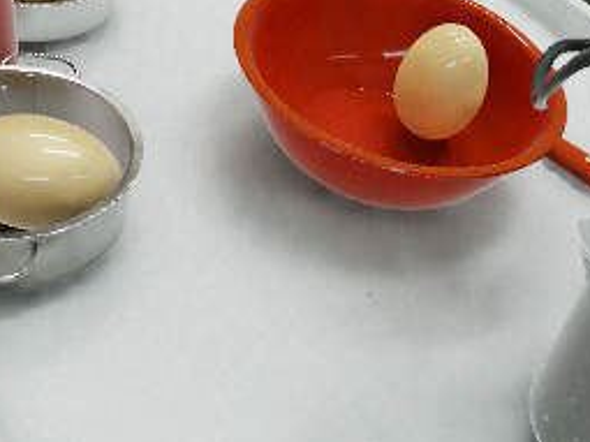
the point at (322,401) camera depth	289 millimeters
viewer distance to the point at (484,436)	291 millimeters
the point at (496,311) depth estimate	335 millimeters
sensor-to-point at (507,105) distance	392 millimeters
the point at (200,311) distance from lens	308 millimeters
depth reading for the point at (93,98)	327 millimeters
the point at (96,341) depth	291 millimeters
